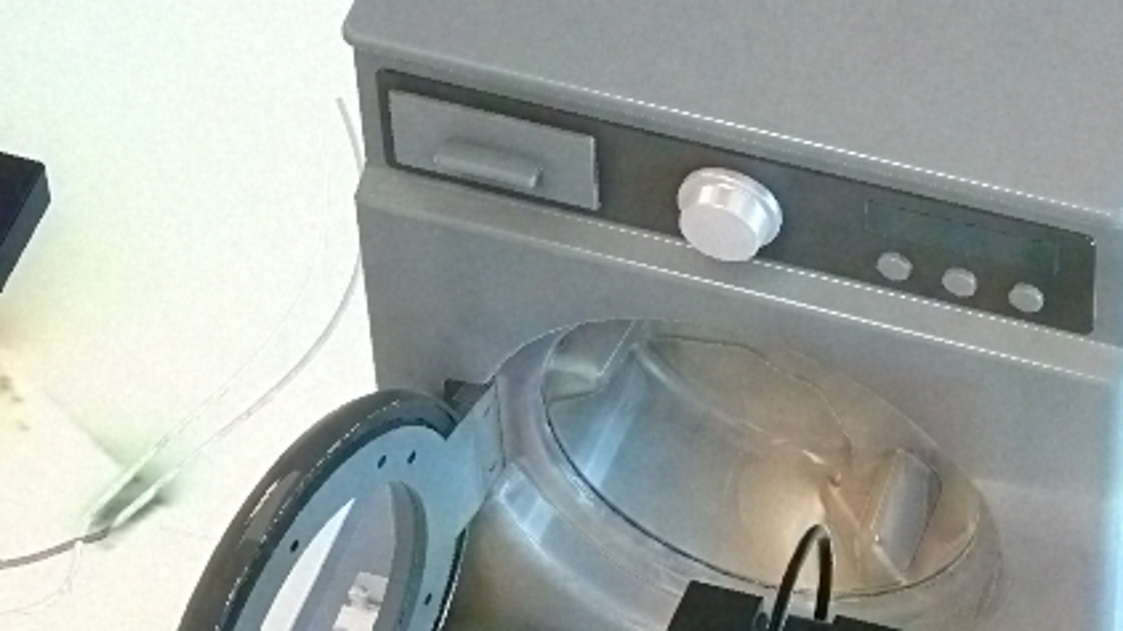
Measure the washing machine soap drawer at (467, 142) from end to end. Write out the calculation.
True span ~ 10.2 cm
Endpoints: (391, 125), (596, 173)
Span in pixels = sqrt((596 - 391)**2 + (173 - 125)**2) = 211 px
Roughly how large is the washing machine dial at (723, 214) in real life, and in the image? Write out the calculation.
True span ~ 4.7 cm
Endpoints: (681, 214), (781, 214)
Span in pixels = 781 - 681 = 100 px
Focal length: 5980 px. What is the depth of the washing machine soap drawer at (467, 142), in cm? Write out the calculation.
Depth = focal length * true span / span in pixels = 5980 * 10.2 / 211 = 289.1 cm
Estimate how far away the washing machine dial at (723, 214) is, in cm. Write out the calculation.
Depth = focal length * true span / span in pixels = 5980 * 4.7 / 100 = 281.1 cm
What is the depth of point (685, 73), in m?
2.771
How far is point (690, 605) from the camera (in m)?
2.625
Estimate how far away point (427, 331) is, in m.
2.913
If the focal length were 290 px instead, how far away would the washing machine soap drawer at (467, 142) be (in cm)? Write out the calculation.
Depth = focal length * true span / span in pixels = 290 * 10.2 / 211 = 14.0 cm
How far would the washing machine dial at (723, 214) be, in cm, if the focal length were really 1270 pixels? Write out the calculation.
Depth = focal length * true span / span in pixels = 1270 * 4.7 / 100 = 59.7 cm
